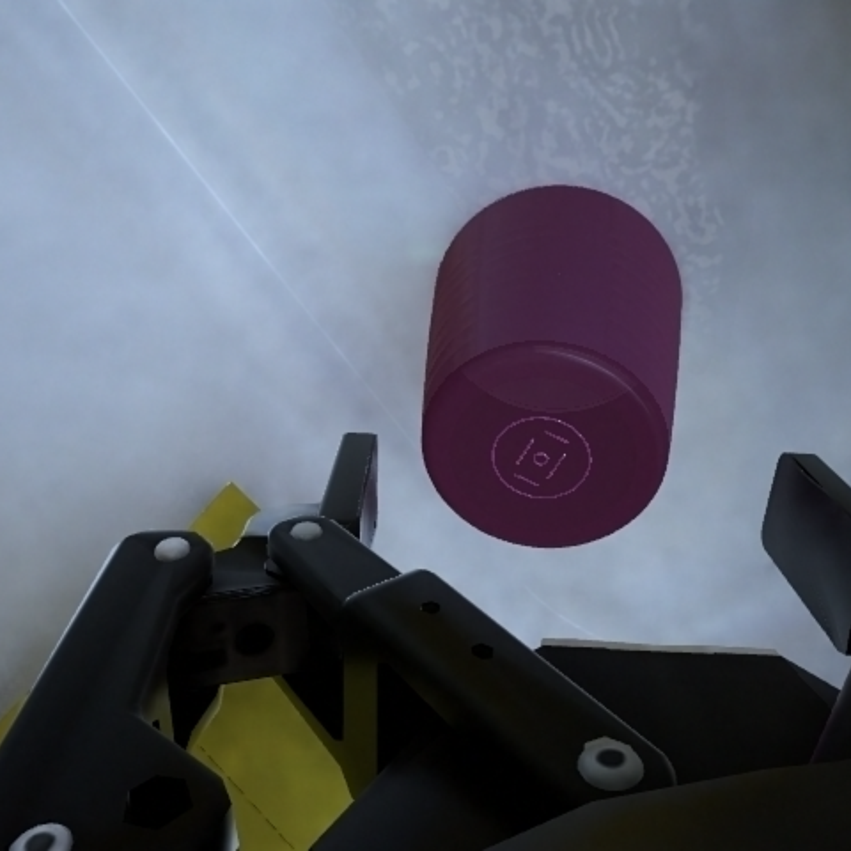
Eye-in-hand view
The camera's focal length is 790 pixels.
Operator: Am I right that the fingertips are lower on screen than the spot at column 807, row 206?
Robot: Yes.
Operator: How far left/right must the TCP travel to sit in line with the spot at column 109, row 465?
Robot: Left by 0.108 m.
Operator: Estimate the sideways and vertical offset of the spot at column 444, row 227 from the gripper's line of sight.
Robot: Left by 0.025 m, up by 0.037 m.
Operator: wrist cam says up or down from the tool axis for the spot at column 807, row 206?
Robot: Up.
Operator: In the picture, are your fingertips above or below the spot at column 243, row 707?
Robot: Above.
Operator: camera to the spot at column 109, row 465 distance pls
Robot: 0.193 m.
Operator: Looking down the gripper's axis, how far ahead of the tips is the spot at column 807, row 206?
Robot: 0.069 m.
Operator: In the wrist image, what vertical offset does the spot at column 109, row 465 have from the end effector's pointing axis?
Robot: Down by 0.009 m.
